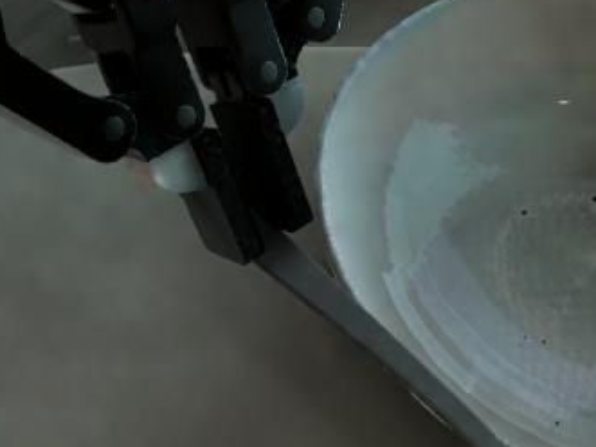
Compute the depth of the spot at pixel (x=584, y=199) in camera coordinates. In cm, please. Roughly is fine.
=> The depth is 29 centimetres.
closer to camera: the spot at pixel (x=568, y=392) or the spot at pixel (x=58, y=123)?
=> It looks like the spot at pixel (x=58, y=123) is nearer.
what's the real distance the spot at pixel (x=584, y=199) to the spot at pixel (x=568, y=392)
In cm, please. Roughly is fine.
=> Straight line: 7 centimetres.
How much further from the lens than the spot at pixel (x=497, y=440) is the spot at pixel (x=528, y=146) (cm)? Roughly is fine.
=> The gap is 11 centimetres.
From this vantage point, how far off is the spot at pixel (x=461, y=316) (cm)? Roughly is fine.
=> Somewhere near 26 centimetres.
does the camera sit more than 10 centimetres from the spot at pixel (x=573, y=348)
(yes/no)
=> yes
